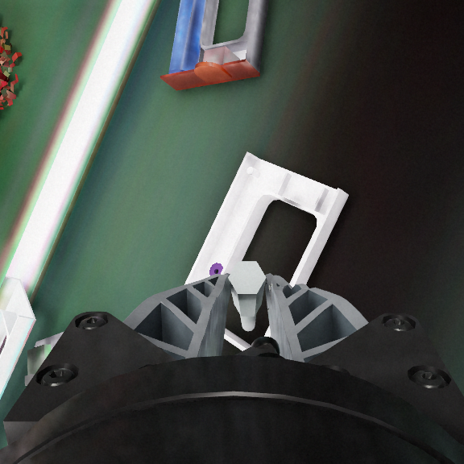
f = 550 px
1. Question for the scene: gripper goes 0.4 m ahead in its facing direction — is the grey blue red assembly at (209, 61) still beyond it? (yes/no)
No
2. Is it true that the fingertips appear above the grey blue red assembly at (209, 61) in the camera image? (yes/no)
No
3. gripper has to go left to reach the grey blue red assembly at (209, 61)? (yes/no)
Yes
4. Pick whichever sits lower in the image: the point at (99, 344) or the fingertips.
The point at (99, 344)
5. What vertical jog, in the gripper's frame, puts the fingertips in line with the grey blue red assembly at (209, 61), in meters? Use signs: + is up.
+0.06
